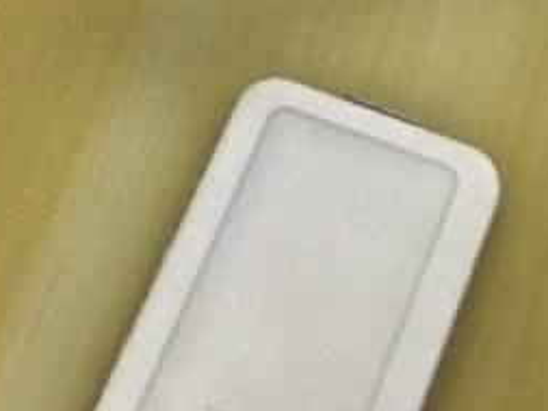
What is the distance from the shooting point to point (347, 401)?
208 mm

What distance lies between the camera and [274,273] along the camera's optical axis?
0.216 metres

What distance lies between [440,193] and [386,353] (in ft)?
0.097

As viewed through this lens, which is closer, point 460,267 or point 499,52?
point 460,267

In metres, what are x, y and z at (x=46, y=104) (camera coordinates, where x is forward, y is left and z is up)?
(0.241, 0.041, 0.018)

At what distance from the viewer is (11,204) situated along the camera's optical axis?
0.234 m

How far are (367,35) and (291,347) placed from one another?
0.067 metres

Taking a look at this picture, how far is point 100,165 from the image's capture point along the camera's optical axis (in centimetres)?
23.7

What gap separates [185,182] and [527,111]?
0.063 metres

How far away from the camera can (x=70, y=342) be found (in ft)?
0.734

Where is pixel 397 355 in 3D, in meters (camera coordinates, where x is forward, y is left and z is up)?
(0.211, -0.020, -0.024)

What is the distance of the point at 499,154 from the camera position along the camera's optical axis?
240 mm

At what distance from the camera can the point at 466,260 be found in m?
0.219

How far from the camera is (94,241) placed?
23.1 cm

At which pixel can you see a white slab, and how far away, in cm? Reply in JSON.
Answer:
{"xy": [351, 323], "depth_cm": 21.3}
